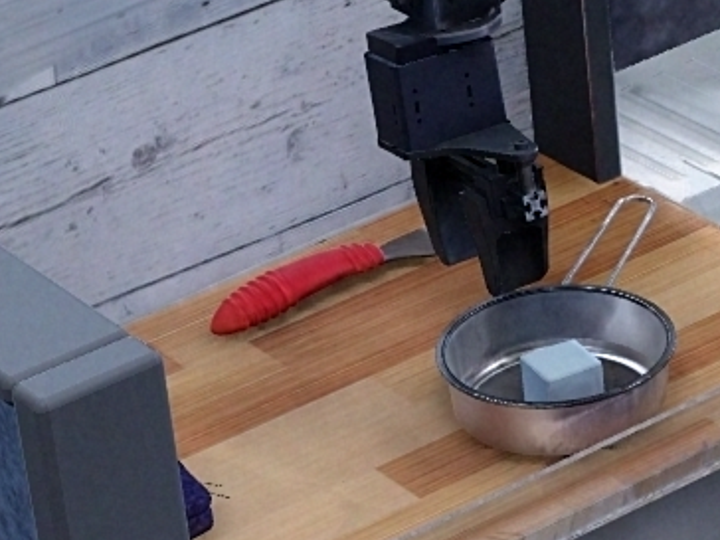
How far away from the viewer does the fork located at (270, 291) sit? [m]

1.62

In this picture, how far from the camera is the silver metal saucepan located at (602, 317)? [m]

1.56

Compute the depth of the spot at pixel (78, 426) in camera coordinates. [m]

1.12

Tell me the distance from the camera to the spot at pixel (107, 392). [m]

1.13

